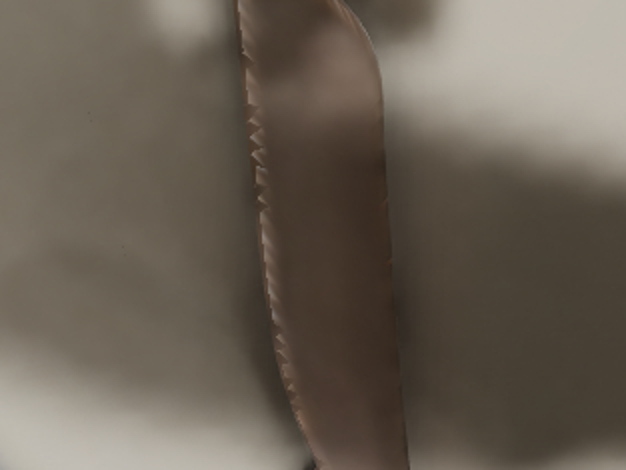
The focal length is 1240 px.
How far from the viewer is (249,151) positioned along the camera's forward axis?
0.199 meters

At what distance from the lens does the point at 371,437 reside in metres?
0.230

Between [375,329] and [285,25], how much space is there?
0.194 ft

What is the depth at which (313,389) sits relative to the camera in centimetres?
22.3

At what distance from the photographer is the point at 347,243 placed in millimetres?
207

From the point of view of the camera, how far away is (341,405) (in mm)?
225

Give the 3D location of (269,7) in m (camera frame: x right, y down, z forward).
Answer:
(-0.007, -0.034, 0.184)

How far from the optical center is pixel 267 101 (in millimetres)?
192

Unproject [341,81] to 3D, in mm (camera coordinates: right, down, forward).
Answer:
(4, -24, 191)

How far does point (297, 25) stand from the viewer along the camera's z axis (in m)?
0.186

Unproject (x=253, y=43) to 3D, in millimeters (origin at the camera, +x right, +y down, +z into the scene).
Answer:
(-9, -29, 187)

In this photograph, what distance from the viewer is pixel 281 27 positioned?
0.186m

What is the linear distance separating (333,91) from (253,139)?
0.015 m

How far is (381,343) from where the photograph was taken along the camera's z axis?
0.219 meters
